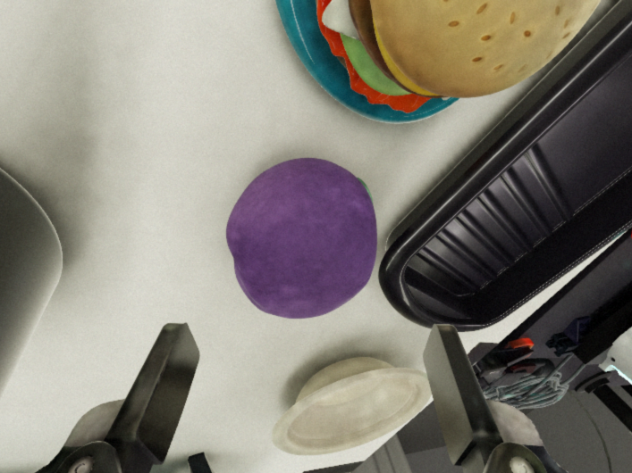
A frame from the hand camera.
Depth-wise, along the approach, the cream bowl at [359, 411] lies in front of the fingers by 0.068 metres.
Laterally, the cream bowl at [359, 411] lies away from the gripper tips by 0.044 metres right.
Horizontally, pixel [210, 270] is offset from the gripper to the left.
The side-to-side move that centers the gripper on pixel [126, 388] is 0.145 metres left.
